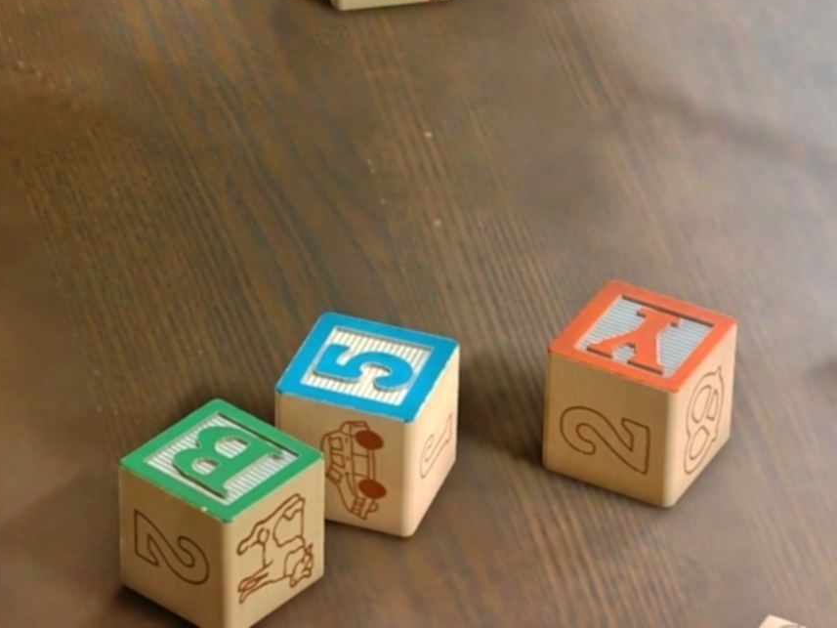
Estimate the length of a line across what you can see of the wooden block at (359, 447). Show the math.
Real size ≈ 4.1 cm
Opposite edges: (343, 522), (387, 325)
Size in the image = √((387 - 343)² + (522 - 325)²) = 202 px
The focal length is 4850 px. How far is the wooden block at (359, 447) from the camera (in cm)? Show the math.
Depth = focal length · real size / size in the image = 4850 · 4.1 / 202 = 98.4 cm
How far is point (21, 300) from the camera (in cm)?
105.0
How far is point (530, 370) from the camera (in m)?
1.028
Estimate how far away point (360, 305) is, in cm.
104.8
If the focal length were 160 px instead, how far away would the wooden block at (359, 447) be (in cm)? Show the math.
Depth = focal length · real size / size in the image = 160 · 4.1 / 202 = 3.2 cm
